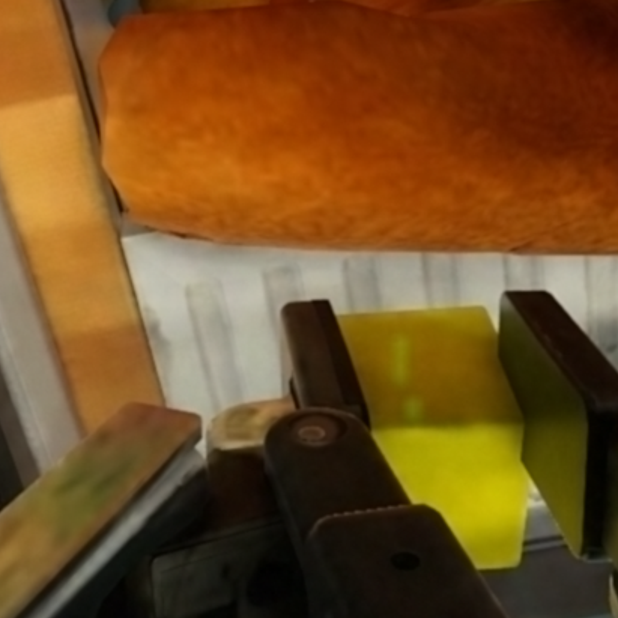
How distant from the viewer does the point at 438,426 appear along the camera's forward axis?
164mm

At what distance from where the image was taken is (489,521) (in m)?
0.17

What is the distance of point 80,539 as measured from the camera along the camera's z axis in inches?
3.98

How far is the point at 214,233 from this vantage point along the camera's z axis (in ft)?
0.78

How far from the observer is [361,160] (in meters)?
0.23

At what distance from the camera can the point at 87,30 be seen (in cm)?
25.6

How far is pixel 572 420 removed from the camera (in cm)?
14.4

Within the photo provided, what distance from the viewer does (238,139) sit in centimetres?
22.8

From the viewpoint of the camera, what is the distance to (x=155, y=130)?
227 mm
